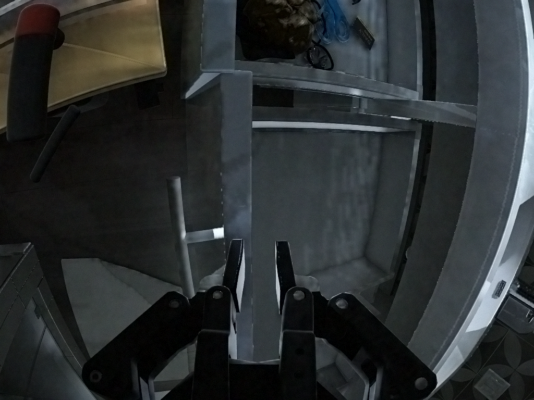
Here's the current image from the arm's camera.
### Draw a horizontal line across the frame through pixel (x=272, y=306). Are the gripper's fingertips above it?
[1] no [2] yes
2

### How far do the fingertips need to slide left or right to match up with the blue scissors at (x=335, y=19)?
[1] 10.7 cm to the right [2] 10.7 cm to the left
1

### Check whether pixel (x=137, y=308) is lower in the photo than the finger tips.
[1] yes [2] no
1

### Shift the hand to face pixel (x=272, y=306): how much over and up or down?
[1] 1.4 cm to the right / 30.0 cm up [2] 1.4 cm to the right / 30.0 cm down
2

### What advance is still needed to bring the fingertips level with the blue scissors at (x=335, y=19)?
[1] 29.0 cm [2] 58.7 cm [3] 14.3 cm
1

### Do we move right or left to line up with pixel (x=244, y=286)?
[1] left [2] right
1

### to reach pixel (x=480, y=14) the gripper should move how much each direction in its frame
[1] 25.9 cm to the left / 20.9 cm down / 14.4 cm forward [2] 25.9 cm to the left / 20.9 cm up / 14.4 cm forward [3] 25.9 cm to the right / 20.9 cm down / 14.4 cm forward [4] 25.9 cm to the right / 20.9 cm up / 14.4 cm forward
4

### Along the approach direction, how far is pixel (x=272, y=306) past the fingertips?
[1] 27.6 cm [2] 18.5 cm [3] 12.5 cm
2

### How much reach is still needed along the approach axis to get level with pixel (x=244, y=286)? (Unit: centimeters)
0.7 cm

